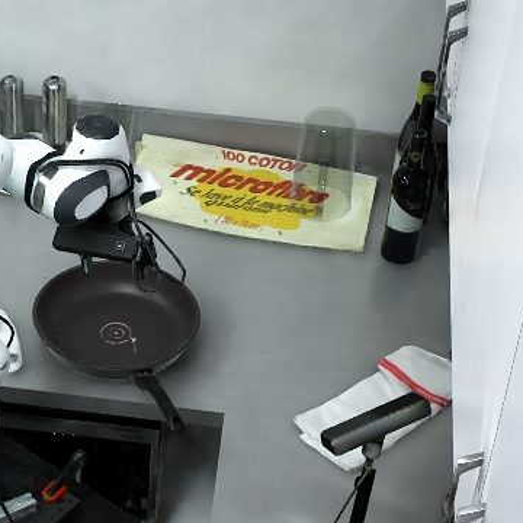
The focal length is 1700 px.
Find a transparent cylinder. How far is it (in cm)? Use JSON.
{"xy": [334, 175], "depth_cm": 342.5}
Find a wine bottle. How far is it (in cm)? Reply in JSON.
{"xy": [410, 198], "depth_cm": 329.4}
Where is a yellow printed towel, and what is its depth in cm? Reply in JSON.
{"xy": [204, 193], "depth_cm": 355.8}
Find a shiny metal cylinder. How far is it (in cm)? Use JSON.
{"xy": [12, 89], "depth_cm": 348.0}
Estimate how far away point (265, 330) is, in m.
3.239
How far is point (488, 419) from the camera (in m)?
1.991
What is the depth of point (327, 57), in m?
3.501
